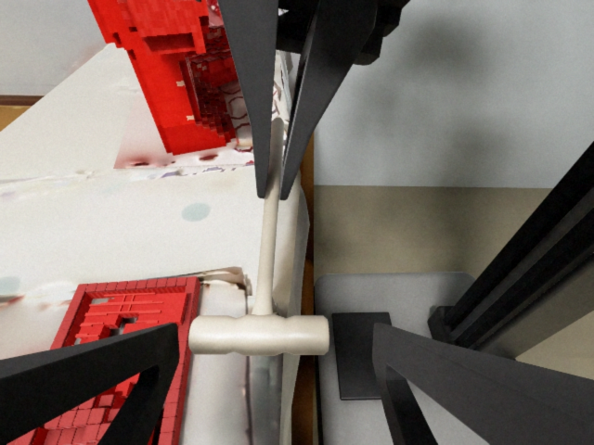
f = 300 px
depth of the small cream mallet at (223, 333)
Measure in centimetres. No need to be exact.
9

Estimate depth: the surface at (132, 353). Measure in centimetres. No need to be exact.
7

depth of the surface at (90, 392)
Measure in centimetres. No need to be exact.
6

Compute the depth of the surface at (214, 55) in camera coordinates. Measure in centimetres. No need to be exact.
42

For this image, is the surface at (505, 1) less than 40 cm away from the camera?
No

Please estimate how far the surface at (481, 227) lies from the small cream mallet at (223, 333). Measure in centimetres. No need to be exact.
138

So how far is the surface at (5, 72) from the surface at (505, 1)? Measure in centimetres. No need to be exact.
164

